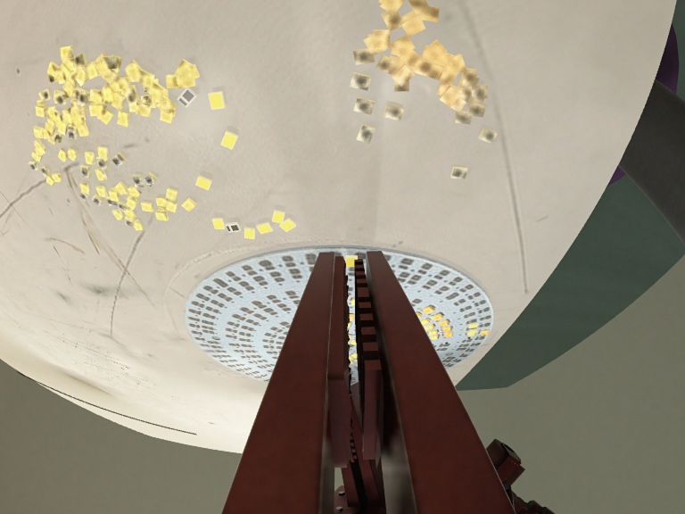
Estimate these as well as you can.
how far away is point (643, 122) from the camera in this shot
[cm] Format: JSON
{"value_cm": 25.3}
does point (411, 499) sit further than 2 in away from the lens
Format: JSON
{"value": false}
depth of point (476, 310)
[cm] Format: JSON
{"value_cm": 11.3}
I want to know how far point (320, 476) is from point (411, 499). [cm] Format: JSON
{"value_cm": 0.8}
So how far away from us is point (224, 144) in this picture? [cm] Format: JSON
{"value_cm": 6.0}
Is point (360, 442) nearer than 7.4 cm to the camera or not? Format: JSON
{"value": false}
